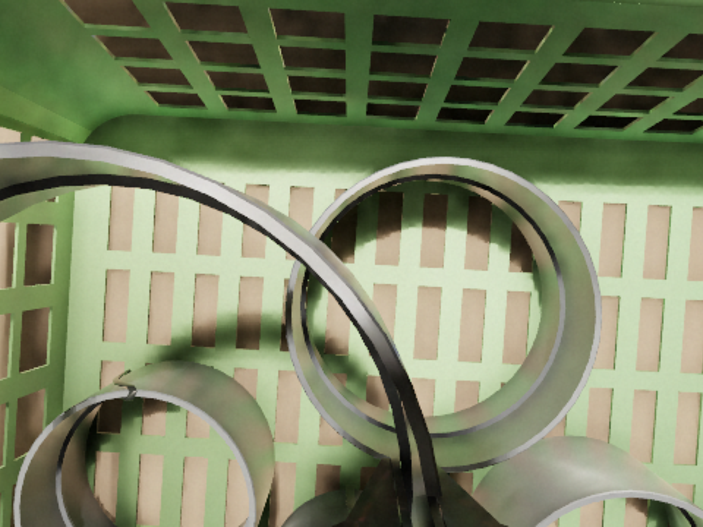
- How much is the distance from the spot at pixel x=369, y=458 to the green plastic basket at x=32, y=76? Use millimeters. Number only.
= 178
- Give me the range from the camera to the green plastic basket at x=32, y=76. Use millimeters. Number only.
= 253
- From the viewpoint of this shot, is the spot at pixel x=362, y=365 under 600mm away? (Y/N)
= Y
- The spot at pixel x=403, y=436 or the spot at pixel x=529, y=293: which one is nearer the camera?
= spot at pixel x=403, y=436
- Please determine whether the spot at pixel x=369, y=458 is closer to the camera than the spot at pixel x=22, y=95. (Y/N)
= N
